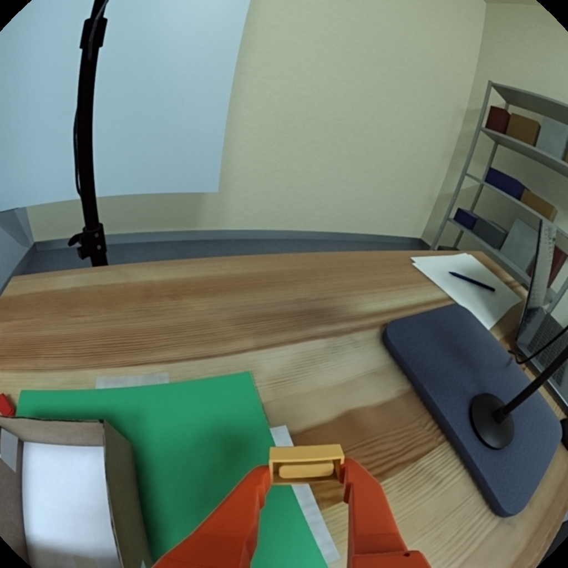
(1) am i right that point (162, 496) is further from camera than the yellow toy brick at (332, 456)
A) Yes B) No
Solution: A
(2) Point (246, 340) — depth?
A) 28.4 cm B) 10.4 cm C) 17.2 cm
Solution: A
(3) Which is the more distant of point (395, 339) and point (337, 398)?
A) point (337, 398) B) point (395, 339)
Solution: B
